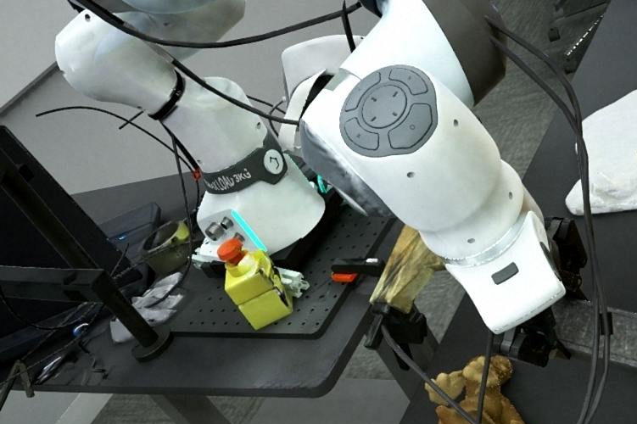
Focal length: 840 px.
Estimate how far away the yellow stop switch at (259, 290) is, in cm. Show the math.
True span ≈ 12.8 cm
Opposite edges: (224, 242), (279, 318)
Span in pixels = √((279 - 224)² + (318 - 242)²) = 94 px
Depth = focal length · true span / span in pixels = 840 · 12.8 / 94 = 114.4 cm
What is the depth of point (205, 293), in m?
1.327
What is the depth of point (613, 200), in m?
1.224
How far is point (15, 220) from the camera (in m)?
1.333
